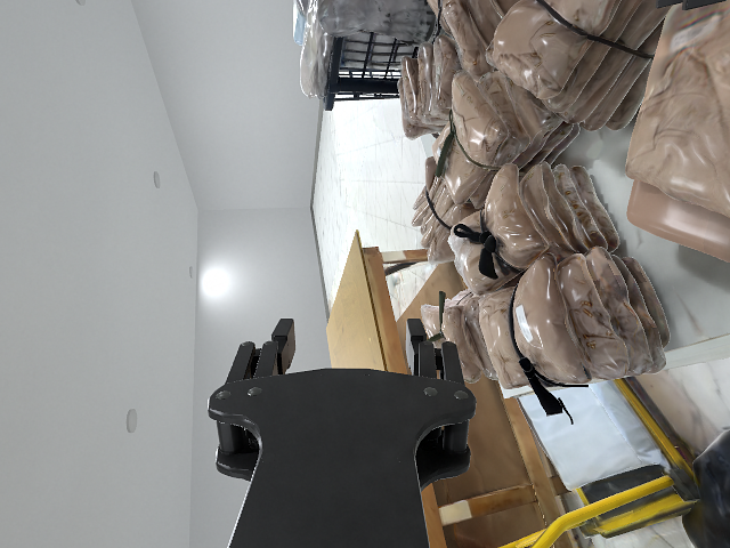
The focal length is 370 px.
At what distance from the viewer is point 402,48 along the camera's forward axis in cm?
79.0

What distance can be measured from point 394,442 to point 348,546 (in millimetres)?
31

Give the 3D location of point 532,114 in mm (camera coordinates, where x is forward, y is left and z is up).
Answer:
(495, -223, 213)

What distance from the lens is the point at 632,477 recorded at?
1334 mm

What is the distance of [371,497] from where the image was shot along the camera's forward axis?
0.087 metres

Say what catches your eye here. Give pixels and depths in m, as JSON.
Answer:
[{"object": "black plastic crate", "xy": [386, 82], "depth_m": 0.833}]

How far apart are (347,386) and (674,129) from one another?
12.79 inches

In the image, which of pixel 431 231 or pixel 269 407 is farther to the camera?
pixel 431 231

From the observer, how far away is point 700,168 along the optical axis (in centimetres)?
27.0

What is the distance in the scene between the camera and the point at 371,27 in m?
0.686

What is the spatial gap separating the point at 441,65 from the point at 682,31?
426mm

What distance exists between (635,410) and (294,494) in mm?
1605

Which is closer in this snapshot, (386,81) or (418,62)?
(418,62)

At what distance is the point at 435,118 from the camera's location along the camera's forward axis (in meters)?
0.721

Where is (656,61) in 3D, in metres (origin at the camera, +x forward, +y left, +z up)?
(0.308, -0.242, 0.177)

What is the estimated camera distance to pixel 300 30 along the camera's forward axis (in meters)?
0.857

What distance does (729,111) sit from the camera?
247 mm

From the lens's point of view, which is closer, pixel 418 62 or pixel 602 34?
pixel 602 34
